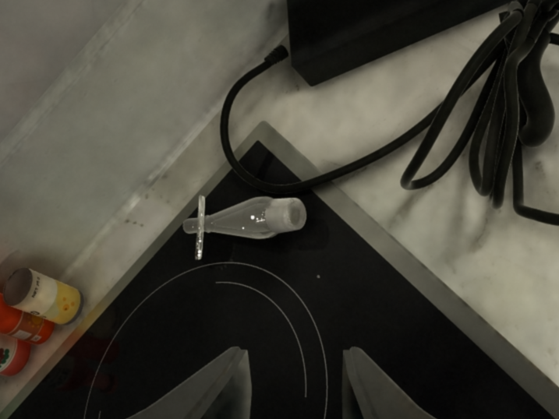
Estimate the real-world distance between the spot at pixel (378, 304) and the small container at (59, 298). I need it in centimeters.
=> It's about 24.0 centimeters.
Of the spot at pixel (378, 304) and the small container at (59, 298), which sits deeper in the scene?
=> I think the small container at (59, 298).
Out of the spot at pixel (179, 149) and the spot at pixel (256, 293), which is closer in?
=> The spot at pixel (256, 293), it seems.
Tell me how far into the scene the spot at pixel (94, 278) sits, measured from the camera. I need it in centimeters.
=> About 53.3 centimeters from the camera.
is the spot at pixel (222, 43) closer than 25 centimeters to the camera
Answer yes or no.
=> No.
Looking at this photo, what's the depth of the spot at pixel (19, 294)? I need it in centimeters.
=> 49.4 centimeters or so.
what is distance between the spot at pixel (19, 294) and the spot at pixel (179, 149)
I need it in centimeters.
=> I get 15.0 centimeters.
